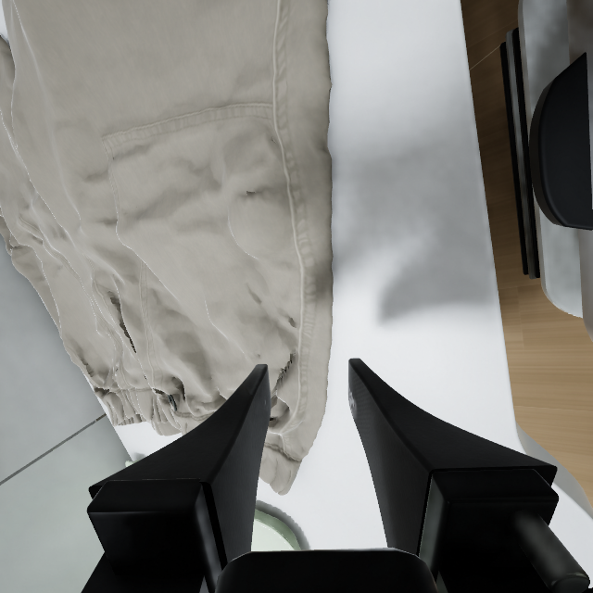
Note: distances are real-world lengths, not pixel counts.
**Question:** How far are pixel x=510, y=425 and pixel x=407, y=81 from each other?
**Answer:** 166mm

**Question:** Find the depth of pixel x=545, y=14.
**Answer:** 286mm

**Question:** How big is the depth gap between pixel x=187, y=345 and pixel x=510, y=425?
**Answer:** 88mm

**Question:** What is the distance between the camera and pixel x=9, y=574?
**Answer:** 339mm

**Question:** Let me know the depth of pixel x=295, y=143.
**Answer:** 116mm

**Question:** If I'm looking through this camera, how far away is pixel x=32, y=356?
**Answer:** 390mm

